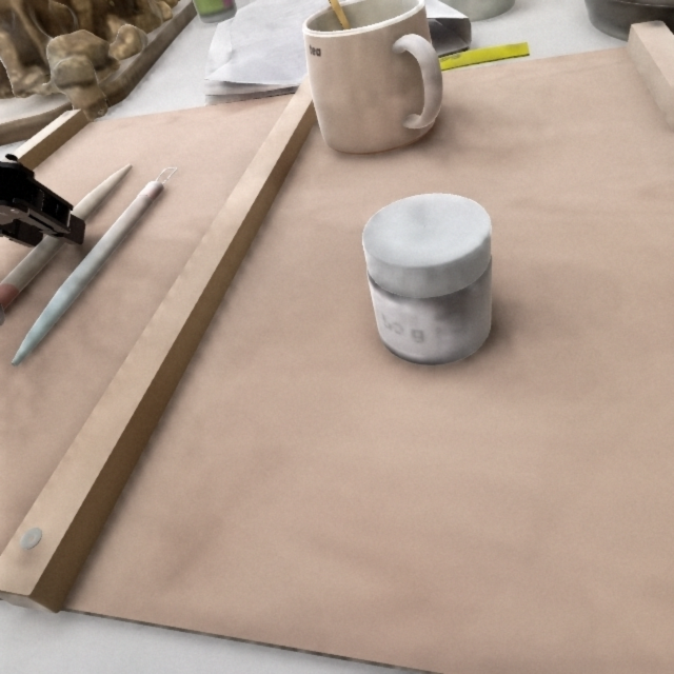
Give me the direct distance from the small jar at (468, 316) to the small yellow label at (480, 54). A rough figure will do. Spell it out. Thirty-six centimetres.
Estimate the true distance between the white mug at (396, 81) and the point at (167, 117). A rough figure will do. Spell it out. Twenty-eight centimetres.
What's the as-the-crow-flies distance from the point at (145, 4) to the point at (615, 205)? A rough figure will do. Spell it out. Seventy-two centimetres.
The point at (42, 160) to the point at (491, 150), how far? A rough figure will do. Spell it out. Forty-two centimetres.
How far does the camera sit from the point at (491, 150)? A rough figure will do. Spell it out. Thirty-four centimetres.
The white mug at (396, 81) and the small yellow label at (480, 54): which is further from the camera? The small yellow label.
